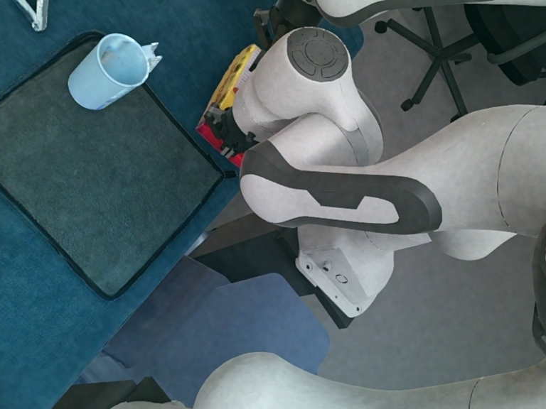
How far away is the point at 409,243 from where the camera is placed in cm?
96.1

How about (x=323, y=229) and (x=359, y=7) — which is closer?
(x=359, y=7)

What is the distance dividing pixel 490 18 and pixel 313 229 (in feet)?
5.806

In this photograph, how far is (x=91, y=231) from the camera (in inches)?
33.70

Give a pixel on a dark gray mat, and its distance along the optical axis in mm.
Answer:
(77, 188), 859 mm

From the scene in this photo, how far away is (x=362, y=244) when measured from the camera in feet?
3.290

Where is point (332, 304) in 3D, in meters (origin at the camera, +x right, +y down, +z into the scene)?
(0.104, 0.174, 1.088)

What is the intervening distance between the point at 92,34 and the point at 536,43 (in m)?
1.871

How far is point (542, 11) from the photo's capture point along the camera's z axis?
224.4 cm

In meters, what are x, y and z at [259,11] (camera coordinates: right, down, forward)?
(-0.021, -0.311, 1.004)

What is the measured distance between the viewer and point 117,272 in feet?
2.839

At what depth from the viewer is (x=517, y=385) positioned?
1.371 feet

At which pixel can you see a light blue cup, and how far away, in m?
[111,63], 0.901 m

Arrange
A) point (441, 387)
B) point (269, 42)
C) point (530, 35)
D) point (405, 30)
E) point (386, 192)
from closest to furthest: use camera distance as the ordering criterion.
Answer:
point (441, 387), point (386, 192), point (269, 42), point (530, 35), point (405, 30)

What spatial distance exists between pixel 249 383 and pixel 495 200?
0.813ft

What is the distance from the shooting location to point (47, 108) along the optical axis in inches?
33.89

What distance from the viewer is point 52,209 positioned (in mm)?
830

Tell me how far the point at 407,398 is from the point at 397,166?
0.198m

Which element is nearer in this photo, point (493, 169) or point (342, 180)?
point (493, 169)
